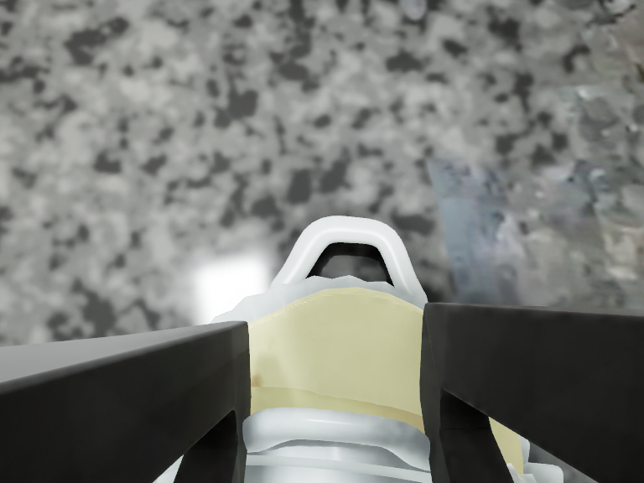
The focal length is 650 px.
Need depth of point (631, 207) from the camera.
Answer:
approx. 15 cm
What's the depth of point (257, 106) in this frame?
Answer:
approx. 16 cm
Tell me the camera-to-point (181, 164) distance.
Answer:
approx. 15 cm
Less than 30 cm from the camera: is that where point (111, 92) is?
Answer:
yes
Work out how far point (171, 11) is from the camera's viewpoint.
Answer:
approx. 16 cm
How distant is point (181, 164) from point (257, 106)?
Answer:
approx. 2 cm
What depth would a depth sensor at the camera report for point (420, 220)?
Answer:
approx. 15 cm
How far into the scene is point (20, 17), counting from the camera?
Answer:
approx. 16 cm
